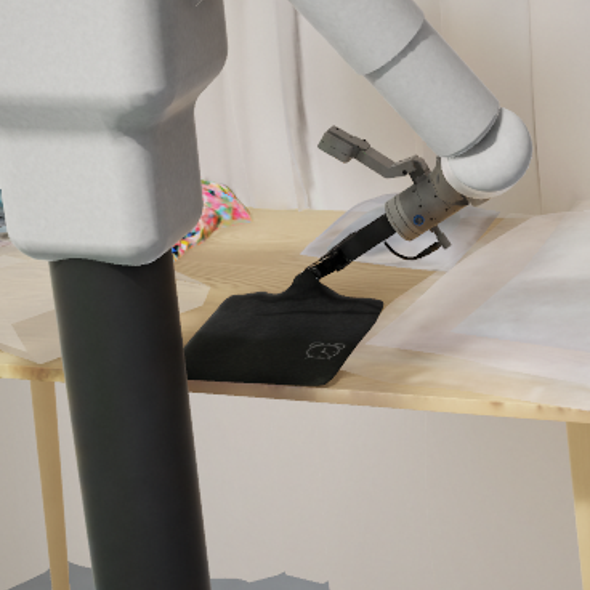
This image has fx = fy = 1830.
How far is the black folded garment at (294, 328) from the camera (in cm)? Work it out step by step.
True size ≈ 20.7 cm
Edges: (203, 324), (366, 332)
Apparent size = √((366 - 203)² + (332 - 324)²) = 163 px
Distance = focal length · true size / apparent size = 1830 · 20.7 / 163 = 232.4 cm
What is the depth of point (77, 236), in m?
1.84
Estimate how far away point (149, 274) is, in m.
1.89
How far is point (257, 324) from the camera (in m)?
2.22
